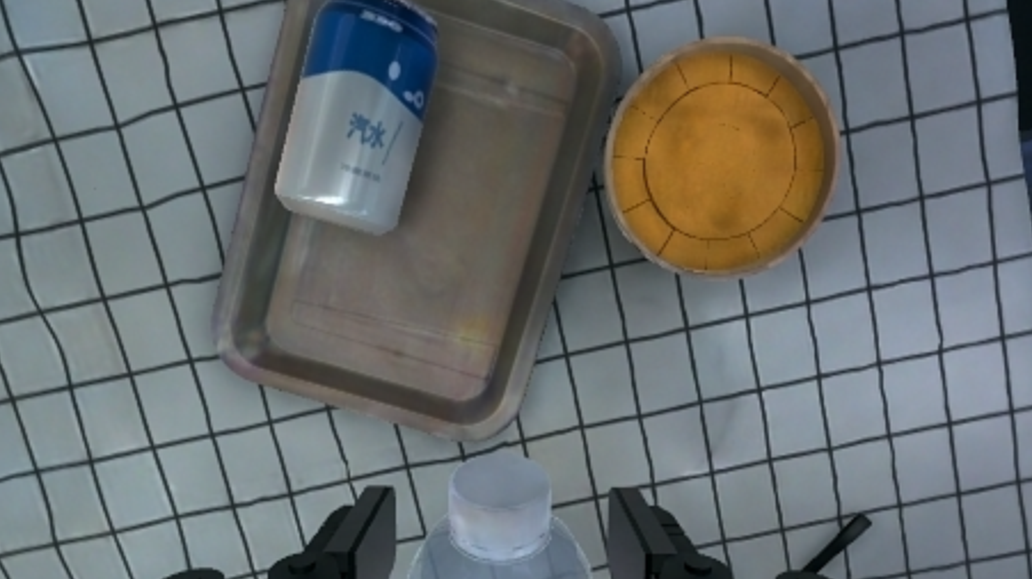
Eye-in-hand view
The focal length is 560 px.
How wide do my fingers need to spread to hold the bowl?
~4.6 inches
What depth does the camera see the bowl at?
~10.9 inches
